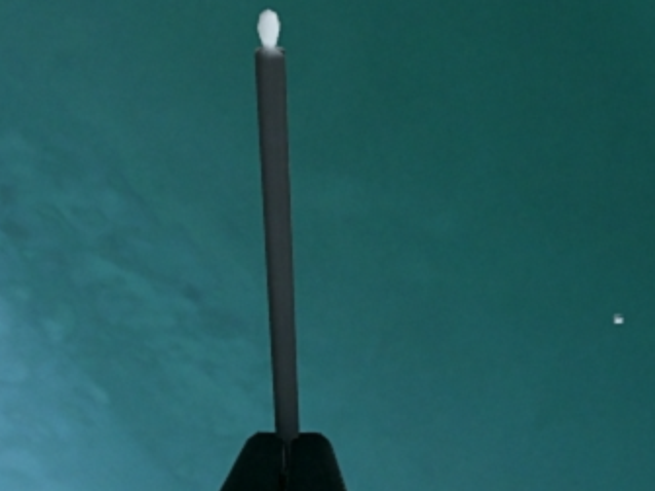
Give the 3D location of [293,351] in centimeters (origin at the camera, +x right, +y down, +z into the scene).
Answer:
(-0.3, 0.9, 9.6)

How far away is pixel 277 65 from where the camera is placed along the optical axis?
0.257 feet

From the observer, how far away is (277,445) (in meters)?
0.10

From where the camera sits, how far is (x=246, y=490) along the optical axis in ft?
0.31

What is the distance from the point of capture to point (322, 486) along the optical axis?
0.310ft

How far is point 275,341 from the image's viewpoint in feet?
0.31

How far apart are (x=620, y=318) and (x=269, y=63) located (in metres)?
0.08

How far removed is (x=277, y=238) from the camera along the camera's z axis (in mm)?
88

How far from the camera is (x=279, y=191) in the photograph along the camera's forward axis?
8.5cm

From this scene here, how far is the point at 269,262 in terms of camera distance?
0.294 feet

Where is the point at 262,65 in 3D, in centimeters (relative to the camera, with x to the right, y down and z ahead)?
(-0.5, -1.3, 7.8)

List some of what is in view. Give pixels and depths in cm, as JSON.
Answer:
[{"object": "thin dark rod", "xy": [279, 226], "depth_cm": 8.7}]
